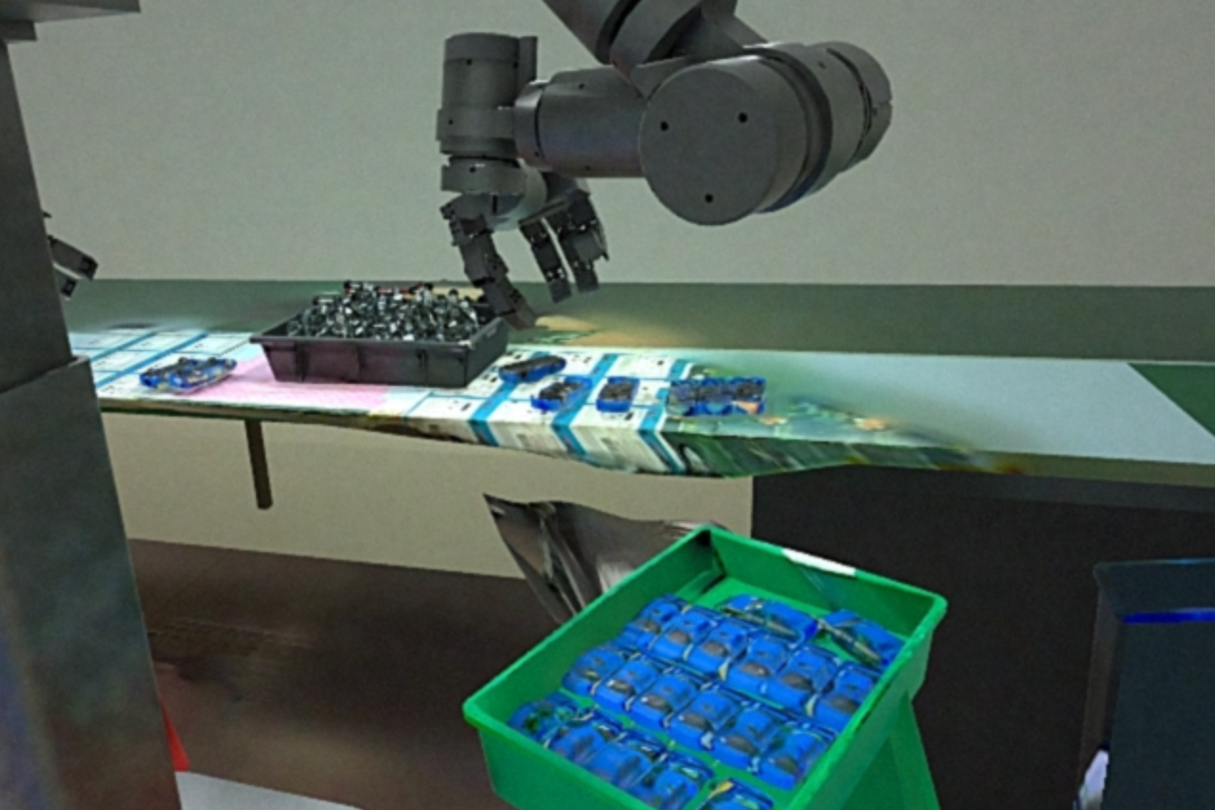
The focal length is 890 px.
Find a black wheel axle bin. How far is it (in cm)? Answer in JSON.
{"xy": [339, 358], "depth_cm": 165.7}
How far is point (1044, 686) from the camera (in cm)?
138.7
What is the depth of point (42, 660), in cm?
68.8
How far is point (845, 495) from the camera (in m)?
1.380
